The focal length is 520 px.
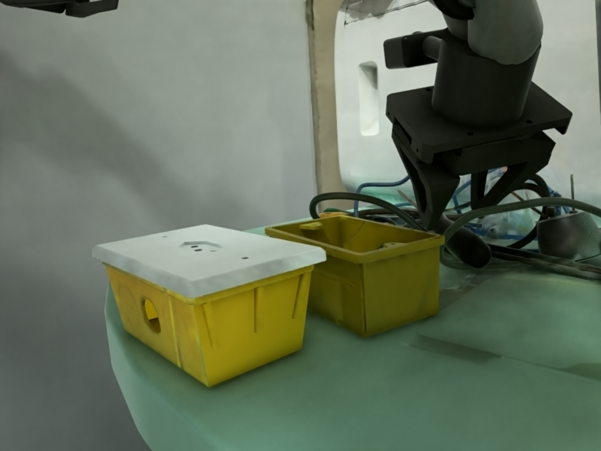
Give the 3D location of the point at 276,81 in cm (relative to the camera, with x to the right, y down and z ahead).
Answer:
(-4.3, -25.9, 93.7)

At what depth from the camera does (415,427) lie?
19.3 cm

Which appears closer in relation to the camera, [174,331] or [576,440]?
[576,440]

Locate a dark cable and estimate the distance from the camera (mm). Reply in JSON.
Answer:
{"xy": [557, 199], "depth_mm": 322}

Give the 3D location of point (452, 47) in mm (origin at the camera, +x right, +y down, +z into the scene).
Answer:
(88, -103, 300)

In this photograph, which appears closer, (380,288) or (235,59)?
(380,288)

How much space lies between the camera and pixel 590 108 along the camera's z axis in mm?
433

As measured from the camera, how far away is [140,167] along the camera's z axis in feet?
2.623

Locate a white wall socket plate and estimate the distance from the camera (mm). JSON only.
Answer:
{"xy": [159, 260], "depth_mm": 251}

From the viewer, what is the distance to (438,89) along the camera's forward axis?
1.063ft

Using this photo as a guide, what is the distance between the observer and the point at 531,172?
0.351 metres

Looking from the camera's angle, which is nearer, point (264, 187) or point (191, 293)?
point (191, 293)

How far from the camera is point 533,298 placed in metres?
0.319

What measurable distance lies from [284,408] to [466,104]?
207 millimetres

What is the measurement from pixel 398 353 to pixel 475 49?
0.567 feet

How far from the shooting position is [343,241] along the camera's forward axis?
0.380m

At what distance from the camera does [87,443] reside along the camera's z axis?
0.796 metres

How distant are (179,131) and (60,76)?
0.188 metres

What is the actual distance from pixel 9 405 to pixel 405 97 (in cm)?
69.1
